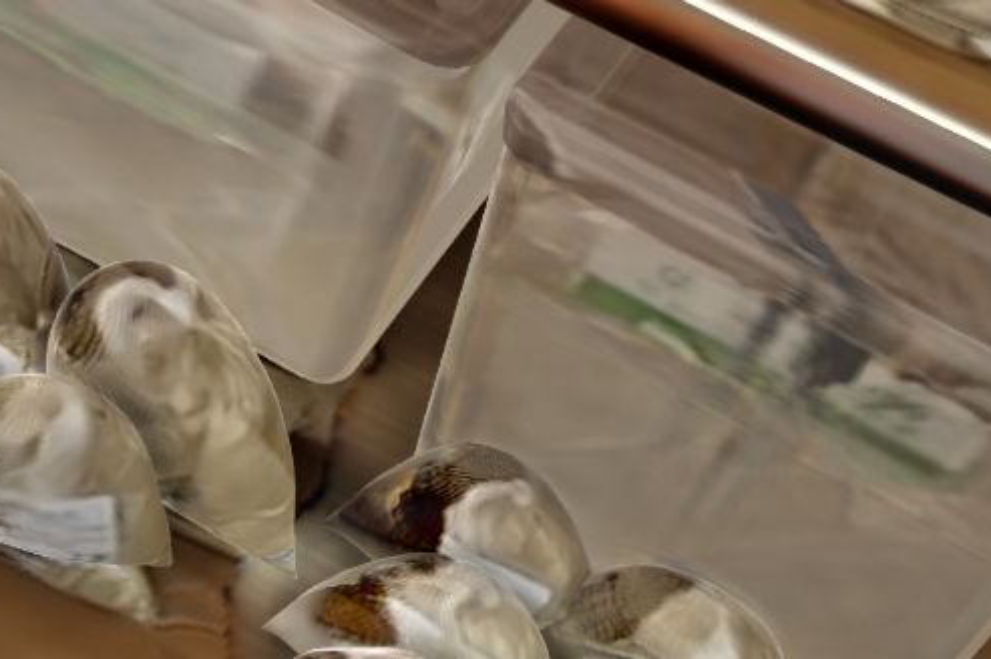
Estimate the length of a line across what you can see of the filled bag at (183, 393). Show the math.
True span ≈ 9.8 cm
Edge pixels: (82, 279), (293, 516)
Span in the image = √((293 − 82)² + (516 − 279)²) = 317 px
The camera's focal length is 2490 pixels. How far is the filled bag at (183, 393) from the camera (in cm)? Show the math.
Depth = focal length × true span / span in the image = 2490 × 9.8 / 317 = 77.0 cm
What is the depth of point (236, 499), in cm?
76.8
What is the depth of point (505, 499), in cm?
76.2
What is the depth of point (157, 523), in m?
0.761
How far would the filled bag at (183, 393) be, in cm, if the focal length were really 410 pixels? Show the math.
Depth = focal length × true span / span in the image = 410 × 9.8 / 317 = 12.7 cm
